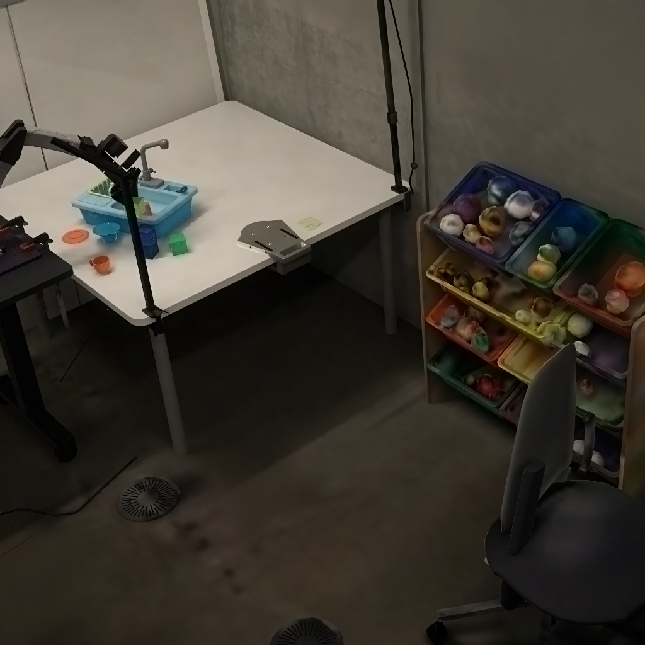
the grey toy faucet located at 155,181 compared to the chair located at 582,550, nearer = The chair.
depth reading for the grey mounting plate located at 285,242 = 3.96 meters.
farther one between the spot at pixel 223,31 and the spot at pixel 313,456 = The spot at pixel 223,31.
the spot at pixel 291,561 camera distance = 3.66 meters.
